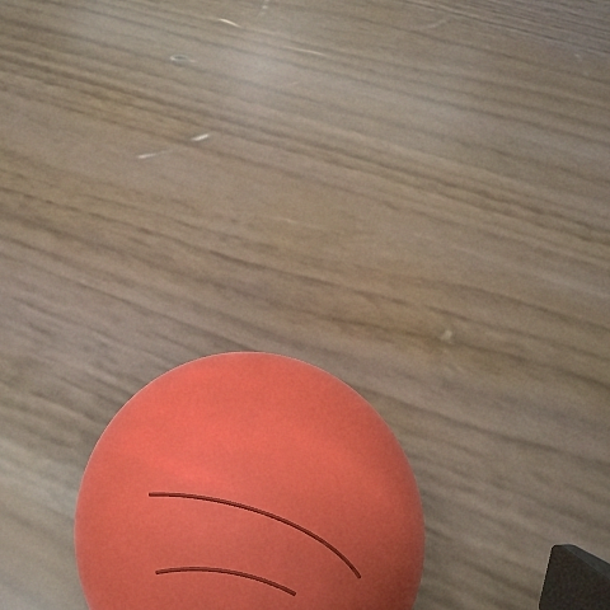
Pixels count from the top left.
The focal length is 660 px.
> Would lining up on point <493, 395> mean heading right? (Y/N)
Y
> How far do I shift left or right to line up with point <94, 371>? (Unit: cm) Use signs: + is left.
3.2
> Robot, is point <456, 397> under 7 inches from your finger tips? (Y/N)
Y
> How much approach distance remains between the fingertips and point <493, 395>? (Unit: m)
0.064
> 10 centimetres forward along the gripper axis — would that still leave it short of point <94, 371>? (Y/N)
N
